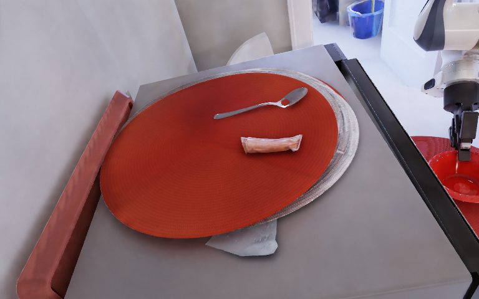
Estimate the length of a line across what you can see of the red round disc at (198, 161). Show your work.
True span ~ 36.3 cm
Edges: (102, 194), (336, 116)
Span in pixels = sqrt((336 - 102)**2 + (194 - 116)**2) = 247 px
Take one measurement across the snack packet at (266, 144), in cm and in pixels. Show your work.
True span ~ 8.3 cm
Edges: (242, 145), (299, 143)
Span in pixels = sqrt((299 - 242)**2 + (145 - 143)**2) = 57 px
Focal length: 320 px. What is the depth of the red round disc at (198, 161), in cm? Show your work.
Depth = focal length * true span / span in pixels = 320 * 36.3 / 247 = 47.0 cm
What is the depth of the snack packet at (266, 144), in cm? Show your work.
Depth = focal length * true span / span in pixels = 320 * 8.3 / 57 = 46.6 cm
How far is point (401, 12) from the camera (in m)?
2.104
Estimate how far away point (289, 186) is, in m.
0.401
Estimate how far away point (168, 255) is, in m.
0.385
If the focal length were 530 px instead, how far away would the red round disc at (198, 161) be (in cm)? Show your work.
Depth = focal length * true span / span in pixels = 530 * 36.3 / 247 = 77.9 cm
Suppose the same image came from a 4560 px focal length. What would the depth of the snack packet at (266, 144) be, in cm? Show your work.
Depth = focal length * true span / span in pixels = 4560 * 8.3 / 57 = 664.0 cm
